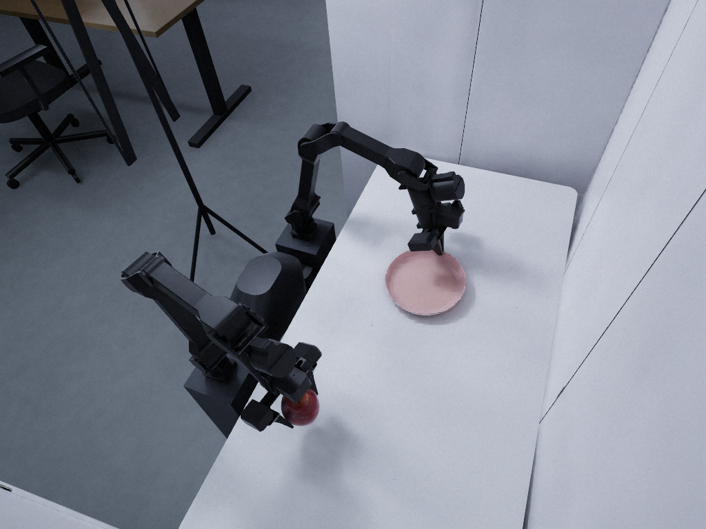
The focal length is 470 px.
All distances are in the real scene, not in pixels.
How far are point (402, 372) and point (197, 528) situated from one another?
0.509m

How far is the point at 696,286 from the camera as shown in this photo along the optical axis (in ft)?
1.450

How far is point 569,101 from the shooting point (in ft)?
4.123

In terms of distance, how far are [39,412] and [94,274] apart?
2.232 feet

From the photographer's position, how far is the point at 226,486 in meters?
0.935

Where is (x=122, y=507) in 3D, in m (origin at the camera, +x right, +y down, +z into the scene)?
(-0.792, 0.835, 1.624)

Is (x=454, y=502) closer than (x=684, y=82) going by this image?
No

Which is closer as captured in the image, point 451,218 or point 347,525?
point 347,525

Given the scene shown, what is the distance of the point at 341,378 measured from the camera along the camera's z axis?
106.1 cm

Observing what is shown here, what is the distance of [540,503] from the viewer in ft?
2.668

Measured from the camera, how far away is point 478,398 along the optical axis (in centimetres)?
101.3

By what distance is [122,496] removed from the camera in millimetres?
1645

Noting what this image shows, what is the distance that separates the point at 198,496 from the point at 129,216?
6.413ft

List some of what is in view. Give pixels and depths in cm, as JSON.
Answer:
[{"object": "pink plate", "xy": [415, 277], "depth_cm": 120.9}]

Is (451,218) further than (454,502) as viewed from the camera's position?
Yes

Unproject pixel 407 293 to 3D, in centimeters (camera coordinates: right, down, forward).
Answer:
(13.7, 7.2, 118.5)

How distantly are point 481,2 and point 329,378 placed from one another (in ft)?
3.150

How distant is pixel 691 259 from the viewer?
464mm
